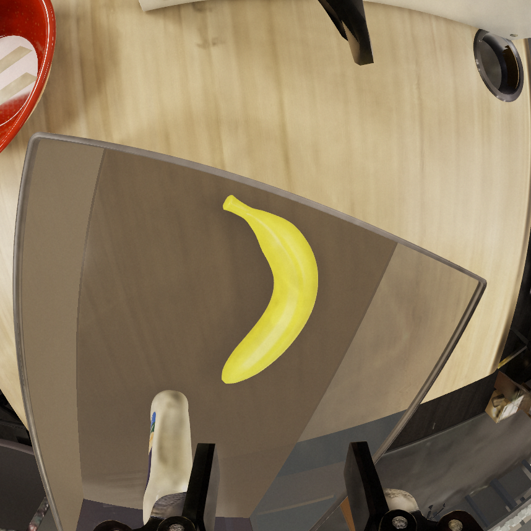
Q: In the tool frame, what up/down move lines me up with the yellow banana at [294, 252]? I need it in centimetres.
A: up 6.0
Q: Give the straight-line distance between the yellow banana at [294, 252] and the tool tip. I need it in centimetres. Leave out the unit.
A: 15.3
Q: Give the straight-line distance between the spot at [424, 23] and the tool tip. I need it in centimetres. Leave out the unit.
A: 36.7
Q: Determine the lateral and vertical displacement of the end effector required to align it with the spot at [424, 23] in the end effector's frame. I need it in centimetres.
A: right 14.5, up 29.0
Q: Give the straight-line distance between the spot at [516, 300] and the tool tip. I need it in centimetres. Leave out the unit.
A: 44.6
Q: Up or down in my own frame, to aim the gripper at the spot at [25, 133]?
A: up
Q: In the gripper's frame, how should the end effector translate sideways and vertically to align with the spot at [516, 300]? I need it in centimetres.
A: right 36.5, down 1.5
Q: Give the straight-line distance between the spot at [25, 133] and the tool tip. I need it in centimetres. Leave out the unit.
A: 29.1
